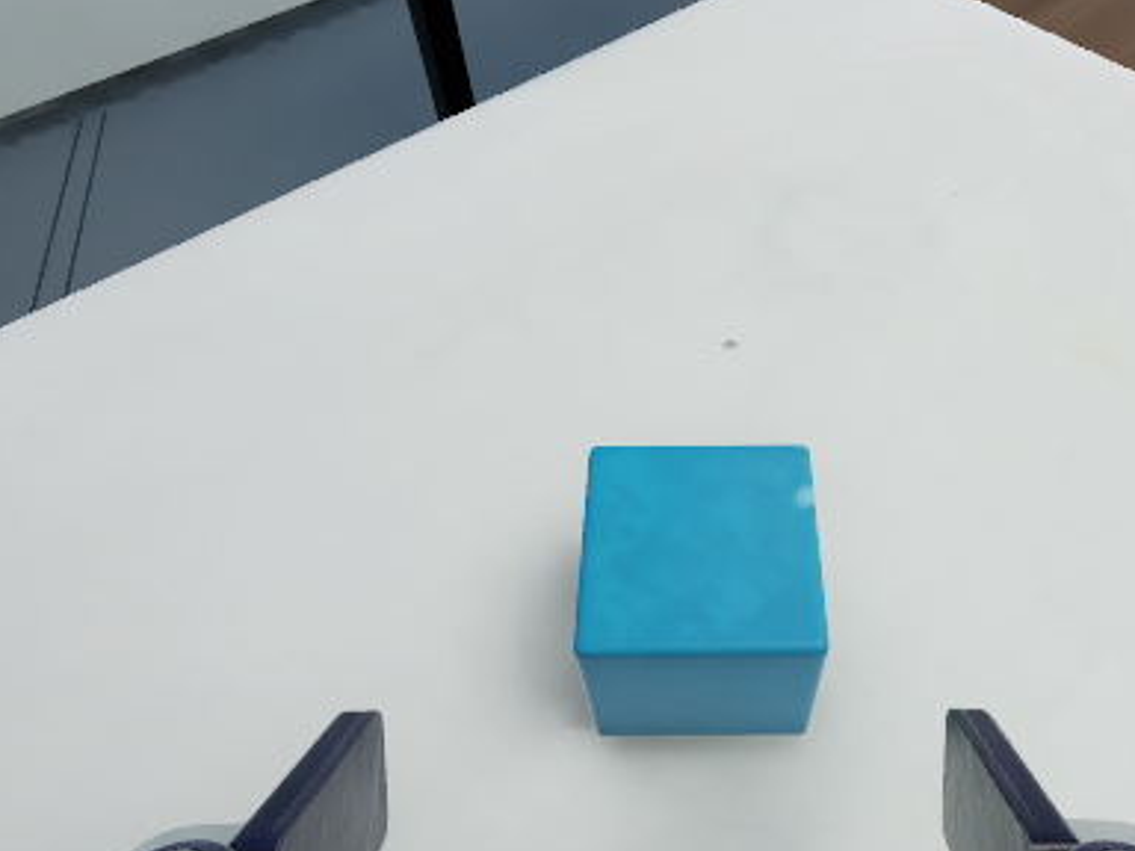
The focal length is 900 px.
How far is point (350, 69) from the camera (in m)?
1.748
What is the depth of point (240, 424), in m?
0.270
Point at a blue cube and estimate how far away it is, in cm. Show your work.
Position in the image: (719, 536)
Opposite edges: (701, 446), (701, 735)
Apparent size = 735 - 446 = 289 px
Actual size ≈ 6.6 cm
Distance = focal length · actual size / apparent size = 900 · 6.6 / 289 = 20.6 cm
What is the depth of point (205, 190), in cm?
152.6
